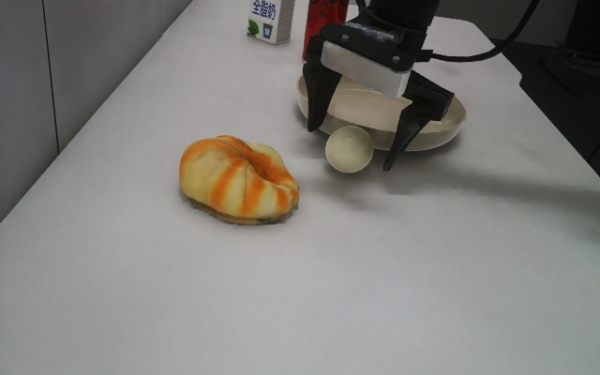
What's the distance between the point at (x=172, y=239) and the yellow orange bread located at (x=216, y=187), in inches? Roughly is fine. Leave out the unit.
2
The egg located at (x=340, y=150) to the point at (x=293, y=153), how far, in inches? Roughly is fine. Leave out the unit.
3
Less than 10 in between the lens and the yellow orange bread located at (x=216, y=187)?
No
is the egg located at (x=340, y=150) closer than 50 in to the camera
Yes
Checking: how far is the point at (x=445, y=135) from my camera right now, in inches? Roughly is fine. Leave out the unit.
24
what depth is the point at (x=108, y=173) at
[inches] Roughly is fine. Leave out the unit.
20
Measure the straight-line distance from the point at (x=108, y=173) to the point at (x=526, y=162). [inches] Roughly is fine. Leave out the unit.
18
